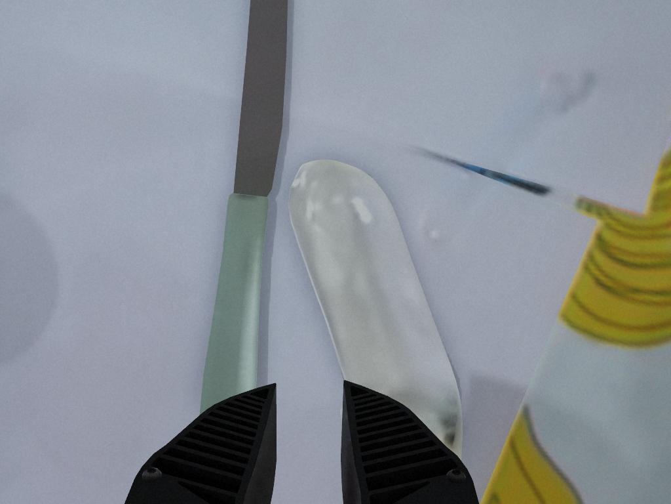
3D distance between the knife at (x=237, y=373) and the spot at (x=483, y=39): 15.1 cm.
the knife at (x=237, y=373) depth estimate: 28.9 cm.
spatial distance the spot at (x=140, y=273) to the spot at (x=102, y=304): 1.8 cm.
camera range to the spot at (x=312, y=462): 30.9 cm.
